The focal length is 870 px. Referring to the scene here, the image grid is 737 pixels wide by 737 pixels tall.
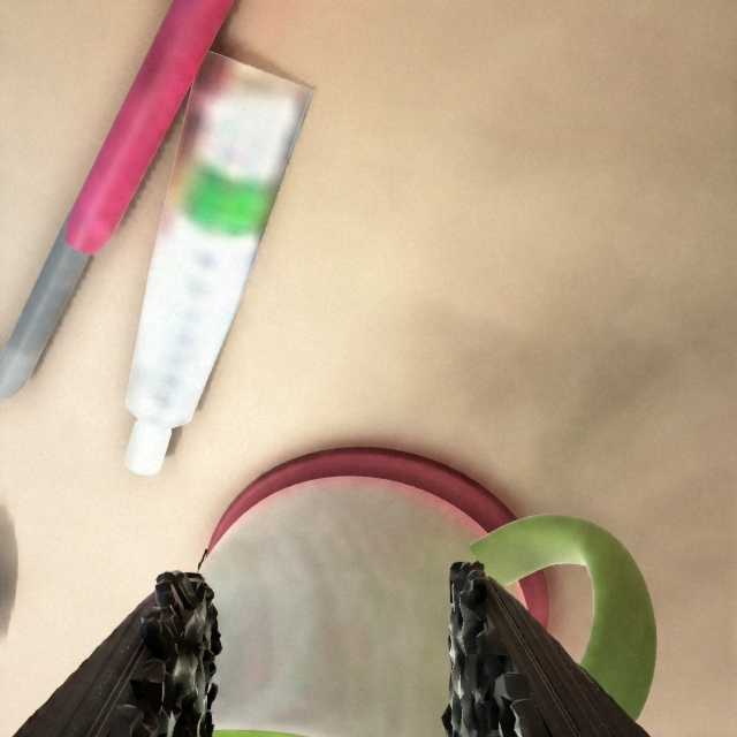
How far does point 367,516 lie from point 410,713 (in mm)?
53

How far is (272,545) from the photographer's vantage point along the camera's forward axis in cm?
17.9

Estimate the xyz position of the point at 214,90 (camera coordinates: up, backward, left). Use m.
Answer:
(0.056, -0.176, 0.031)

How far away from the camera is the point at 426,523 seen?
0.621ft

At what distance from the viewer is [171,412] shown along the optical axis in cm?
20.3

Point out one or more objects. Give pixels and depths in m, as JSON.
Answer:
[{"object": "pink pen", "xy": [113, 164], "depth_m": 0.179}]

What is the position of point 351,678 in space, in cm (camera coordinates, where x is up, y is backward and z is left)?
(-5.0, -14.1, 0.3)

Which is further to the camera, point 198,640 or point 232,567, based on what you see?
point 232,567

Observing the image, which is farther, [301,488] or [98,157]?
[301,488]

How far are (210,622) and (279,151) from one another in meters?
0.115

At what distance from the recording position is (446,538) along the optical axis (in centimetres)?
18.8

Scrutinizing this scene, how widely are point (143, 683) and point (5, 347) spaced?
0.513 ft

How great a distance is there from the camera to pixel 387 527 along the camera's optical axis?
0.599 feet

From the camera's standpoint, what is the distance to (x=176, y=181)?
0.602ft

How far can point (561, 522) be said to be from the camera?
169 millimetres

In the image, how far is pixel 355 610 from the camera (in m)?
0.156

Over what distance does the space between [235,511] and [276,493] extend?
1.5 cm

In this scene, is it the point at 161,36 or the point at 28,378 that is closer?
the point at 161,36
